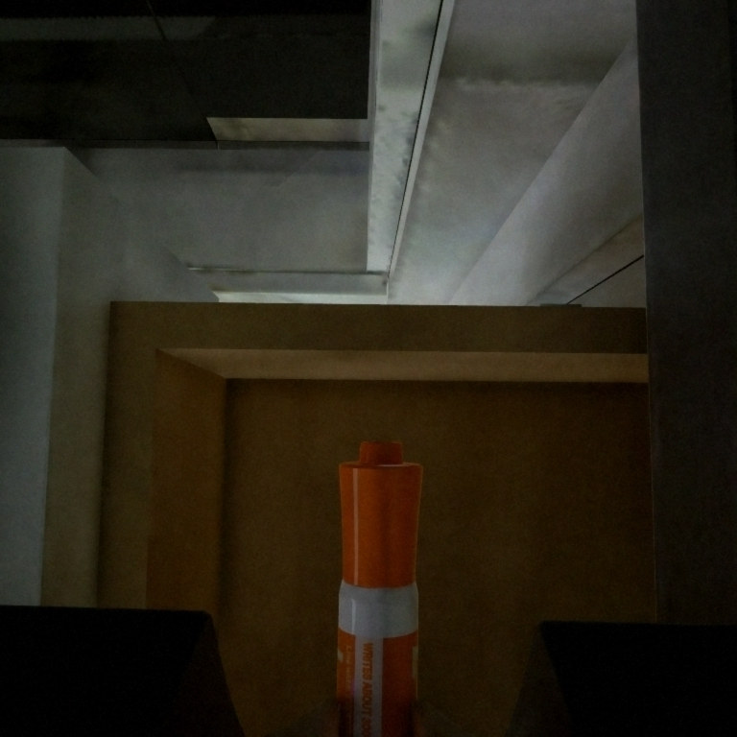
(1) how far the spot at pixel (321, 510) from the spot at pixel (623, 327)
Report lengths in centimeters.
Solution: It's about 13.5 centimeters.
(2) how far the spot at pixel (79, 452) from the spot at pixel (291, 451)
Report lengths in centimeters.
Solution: It's about 11.2 centimeters.
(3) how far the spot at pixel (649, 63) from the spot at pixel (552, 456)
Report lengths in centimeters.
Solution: It's about 15.9 centimeters.
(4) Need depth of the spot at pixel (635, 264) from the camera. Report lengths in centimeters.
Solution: Somewhere near 25.0 centimeters.
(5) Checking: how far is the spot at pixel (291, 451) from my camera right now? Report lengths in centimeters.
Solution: The spot at pixel (291, 451) sits about 25.9 centimeters away.
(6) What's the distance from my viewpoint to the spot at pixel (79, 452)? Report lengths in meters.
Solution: 0.154 meters from the camera.
